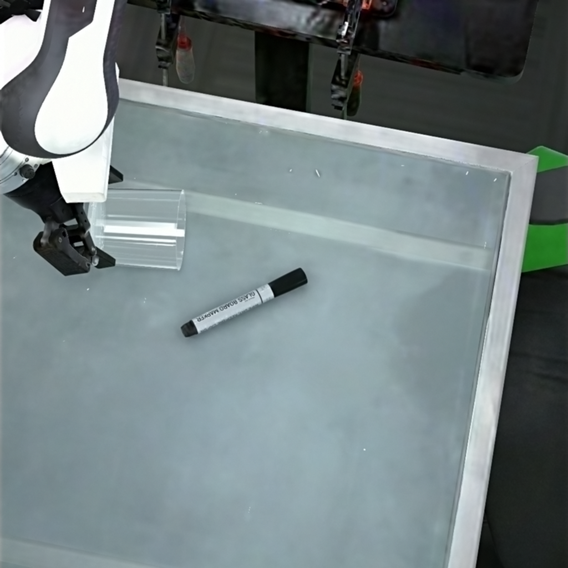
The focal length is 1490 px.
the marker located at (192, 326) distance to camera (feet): 5
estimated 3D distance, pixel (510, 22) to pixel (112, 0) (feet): 2
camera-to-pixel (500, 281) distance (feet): 5
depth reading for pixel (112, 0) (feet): 4
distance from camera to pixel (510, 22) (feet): 5
